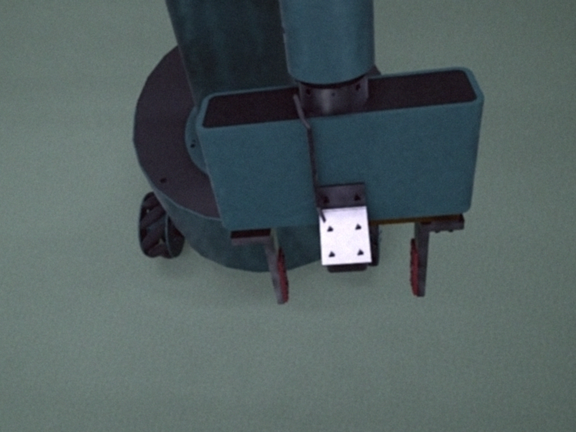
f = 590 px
Pixel (x=236, y=4) appears at a camera distance of 0.74 m.
Straight-line distance, pixel (x=304, y=42) to pixel (x=341, y=248): 0.12 m.
The real-world distance between pixel (x=424, y=179) and pixel (x=154, y=75) is approximately 0.93 m.
Going straight from pixel (x=424, y=140) to pixel (x=140, y=109) covers 0.90 m.
From where the picture was taken, pixel (x=424, y=140) is about 0.32 m away.
